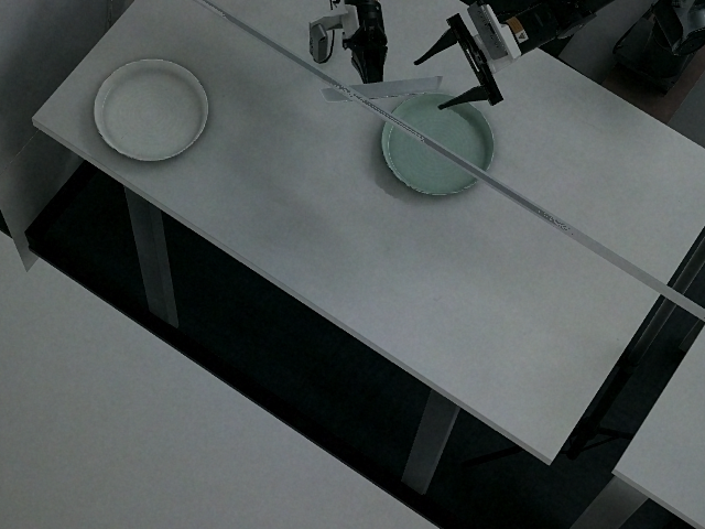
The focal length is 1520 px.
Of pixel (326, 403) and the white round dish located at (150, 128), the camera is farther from pixel (326, 403).
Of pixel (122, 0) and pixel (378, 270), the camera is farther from pixel (122, 0).
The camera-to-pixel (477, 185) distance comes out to 8.1 feet.
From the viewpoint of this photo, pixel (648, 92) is 8.4 feet away.
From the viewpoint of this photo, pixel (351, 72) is 8.3 feet away.
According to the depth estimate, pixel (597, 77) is 8.5 feet from the camera.
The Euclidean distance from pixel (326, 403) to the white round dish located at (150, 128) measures 2.8 feet.
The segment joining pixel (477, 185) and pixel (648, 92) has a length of 1.2 feet.
